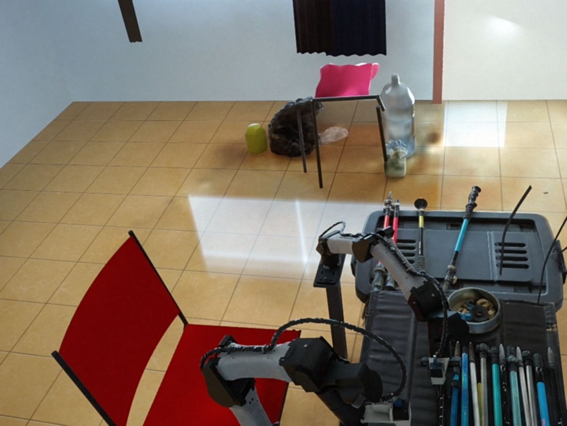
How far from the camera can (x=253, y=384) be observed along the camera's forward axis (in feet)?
4.322

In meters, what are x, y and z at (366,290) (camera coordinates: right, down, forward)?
(0.287, 0.268, 2.089)

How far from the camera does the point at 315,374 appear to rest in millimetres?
1088

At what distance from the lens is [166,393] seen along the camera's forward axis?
191.7cm

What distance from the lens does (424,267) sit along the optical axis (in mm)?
2113

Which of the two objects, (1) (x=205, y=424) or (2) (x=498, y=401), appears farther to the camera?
(1) (x=205, y=424)

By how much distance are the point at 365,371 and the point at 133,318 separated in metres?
1.029

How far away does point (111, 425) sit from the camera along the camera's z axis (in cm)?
169.5

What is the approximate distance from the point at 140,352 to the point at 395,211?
110.5 centimetres

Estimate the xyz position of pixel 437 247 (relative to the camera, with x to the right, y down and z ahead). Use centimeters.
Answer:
(56.8, 12.6, 224.3)

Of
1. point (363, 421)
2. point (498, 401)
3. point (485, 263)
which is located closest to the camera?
point (363, 421)

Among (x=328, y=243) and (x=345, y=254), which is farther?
(x=345, y=254)

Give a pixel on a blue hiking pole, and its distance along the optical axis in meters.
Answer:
(463, 417), 1.553 meters

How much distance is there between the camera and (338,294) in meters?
2.163

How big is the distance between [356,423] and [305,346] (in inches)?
7.29

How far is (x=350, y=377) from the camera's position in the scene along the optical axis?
3.523 feet

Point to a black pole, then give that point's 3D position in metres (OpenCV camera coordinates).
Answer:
(551, 360), at (0.737, 0.404, 1.668)

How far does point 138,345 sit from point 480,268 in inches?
46.71

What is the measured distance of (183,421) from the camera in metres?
1.847
